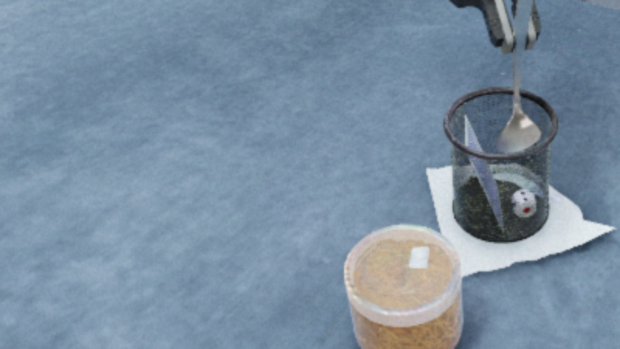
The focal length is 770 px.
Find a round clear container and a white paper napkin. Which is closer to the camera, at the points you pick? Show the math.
Round clear container: at (397, 348), depth ≈ 52.1 cm
White paper napkin: at (560, 227), depth ≈ 63.0 cm
Comparison: 52.1 < 63.0
Closer: round clear container
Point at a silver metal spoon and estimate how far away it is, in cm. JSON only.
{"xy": [512, 137], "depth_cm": 59.6}
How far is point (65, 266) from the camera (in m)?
0.644
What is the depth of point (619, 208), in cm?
64.9
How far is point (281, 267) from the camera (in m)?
0.624
